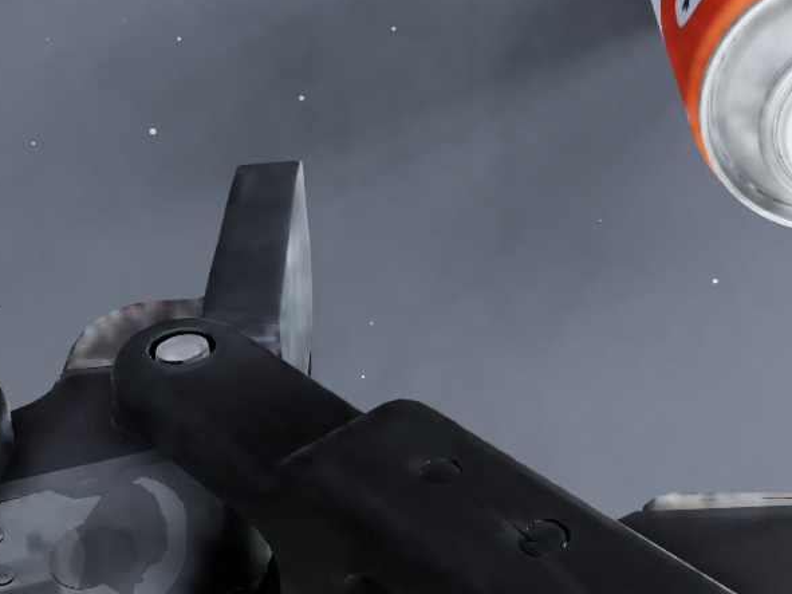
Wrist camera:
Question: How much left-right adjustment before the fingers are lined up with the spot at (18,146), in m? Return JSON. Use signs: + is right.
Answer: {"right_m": -0.142}

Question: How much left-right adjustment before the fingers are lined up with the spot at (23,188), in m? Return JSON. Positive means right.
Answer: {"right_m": -0.142}

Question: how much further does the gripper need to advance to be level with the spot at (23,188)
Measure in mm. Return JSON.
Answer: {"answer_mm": 230}

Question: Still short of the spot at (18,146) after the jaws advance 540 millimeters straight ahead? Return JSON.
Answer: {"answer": false}

